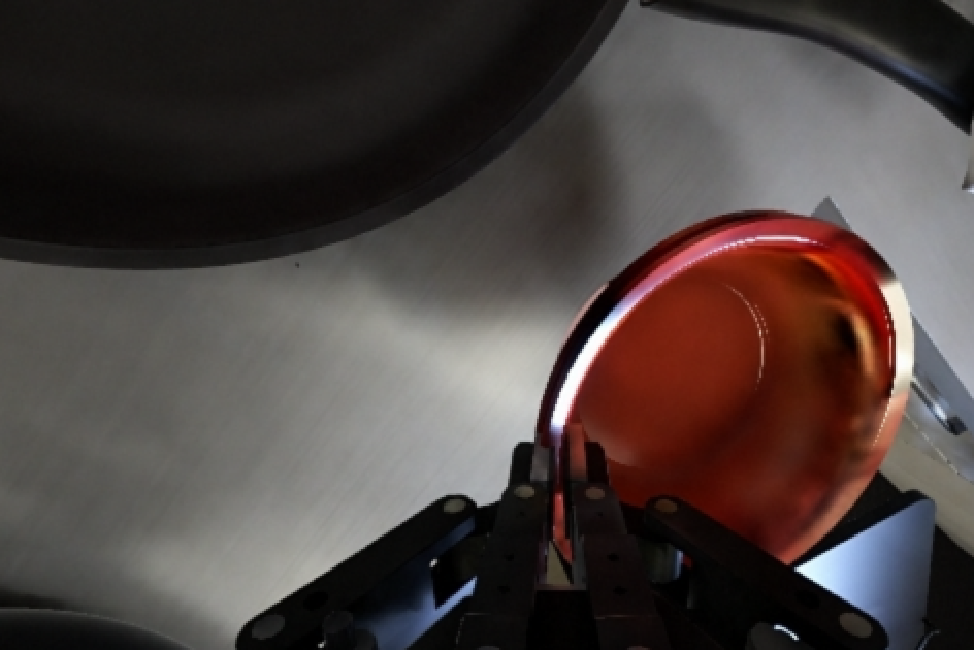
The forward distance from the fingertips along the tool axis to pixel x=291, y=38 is four centimetres.
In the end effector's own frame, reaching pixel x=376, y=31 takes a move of six centimetres to the left, fourteen centimetres up and five centimetres forward.
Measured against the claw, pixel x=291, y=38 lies left.
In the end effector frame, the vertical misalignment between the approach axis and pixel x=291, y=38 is thirteen centimetres up.
